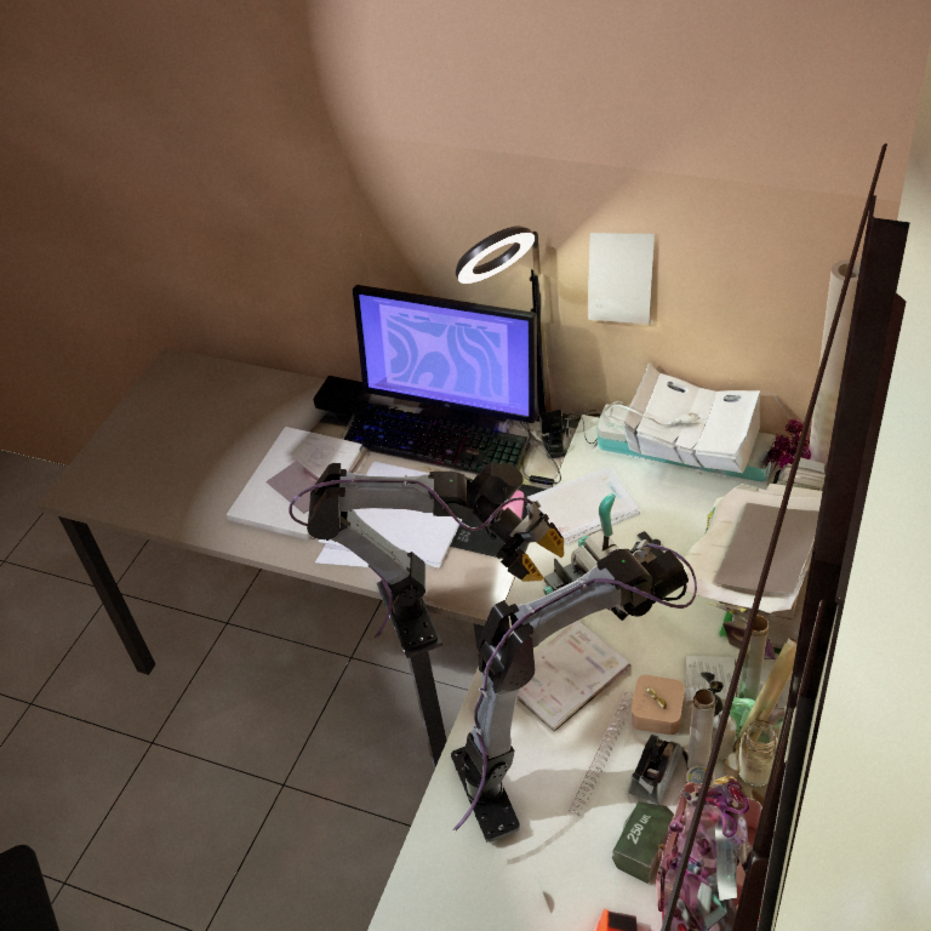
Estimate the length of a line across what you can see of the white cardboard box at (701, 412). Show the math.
True size ≈ 26.3 cm
Endpoints: (634, 396), (749, 425)
Size in the image = √((749 - 634)² + (425 - 396)²) = 119 px
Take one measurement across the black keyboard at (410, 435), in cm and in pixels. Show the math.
True size ≈ 44.5 cm
Endpoints: (350, 423), (521, 458)
Size in the image = √((521 - 350)² + (458 - 423)²) = 175 px
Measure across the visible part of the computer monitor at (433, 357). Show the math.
True size ≈ 44.8 cm
Endpoints: (358, 346), (537, 374)
Size in the image = √((537 - 358)² + (374 - 346)²) = 181 px
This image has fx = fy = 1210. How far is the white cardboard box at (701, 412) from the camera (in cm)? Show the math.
Depth = focal length · true size / size in the image = 1210 · 26.3 / 119 = 267.4 cm
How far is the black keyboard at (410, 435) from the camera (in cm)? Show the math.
Depth = focal length · true size / size in the image = 1210 · 44.5 / 175 = 307.7 cm
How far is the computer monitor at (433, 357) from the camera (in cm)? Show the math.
Depth = focal length · true size / size in the image = 1210 · 44.8 / 181 = 299.5 cm
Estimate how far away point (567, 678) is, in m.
2.445
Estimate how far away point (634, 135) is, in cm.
240.8
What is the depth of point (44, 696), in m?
3.469
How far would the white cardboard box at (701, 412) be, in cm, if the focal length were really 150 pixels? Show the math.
Depth = focal length · true size / size in the image = 150 · 26.3 / 119 = 33.2 cm
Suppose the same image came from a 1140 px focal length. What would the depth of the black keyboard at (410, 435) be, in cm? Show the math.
Depth = focal length · true size / size in the image = 1140 · 44.5 / 175 = 289.9 cm
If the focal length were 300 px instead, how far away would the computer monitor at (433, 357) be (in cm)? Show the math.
Depth = focal length · true size / size in the image = 300 · 44.8 / 181 = 74.3 cm
